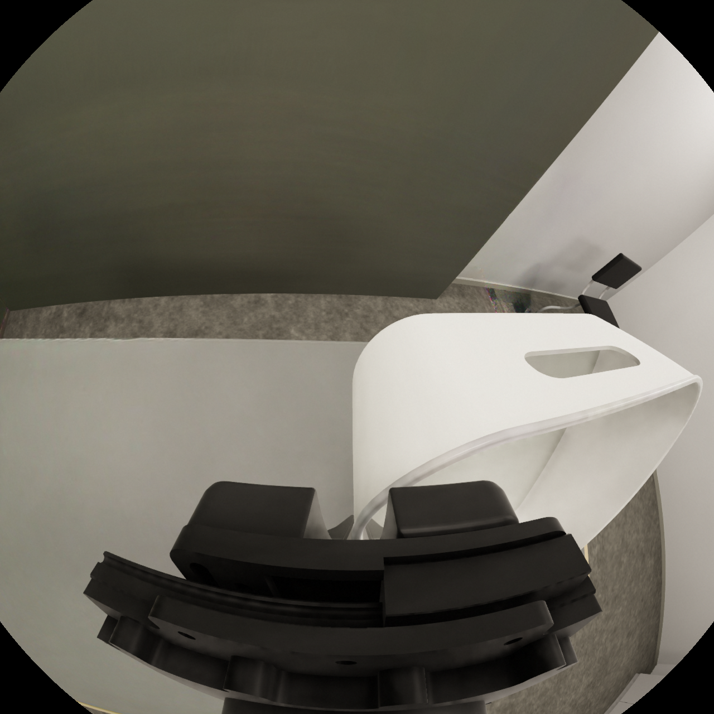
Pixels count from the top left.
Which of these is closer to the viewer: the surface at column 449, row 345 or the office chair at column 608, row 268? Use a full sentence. Comparing how far the surface at column 449, row 345 and the office chair at column 608, row 268 are from the camera, the nearer is the surface at column 449, row 345.
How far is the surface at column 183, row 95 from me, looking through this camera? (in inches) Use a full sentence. Seen from the camera, the surface at column 183, row 95 lies at a depth of 19.1 inches.
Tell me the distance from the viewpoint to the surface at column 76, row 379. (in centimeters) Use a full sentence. The depth of the surface at column 76, row 379 is 31.8 centimeters.
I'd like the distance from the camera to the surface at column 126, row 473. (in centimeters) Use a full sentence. Looking through the camera, the surface at column 126, row 473 is about 30.1 centimeters away.
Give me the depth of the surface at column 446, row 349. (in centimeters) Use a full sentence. The distance from the camera to the surface at column 446, row 349 is 10.8 centimeters.
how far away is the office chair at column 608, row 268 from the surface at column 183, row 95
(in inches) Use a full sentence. A string stretched from the surface at column 183, row 95 to the office chair at column 608, row 268 would measure 82.6 inches.
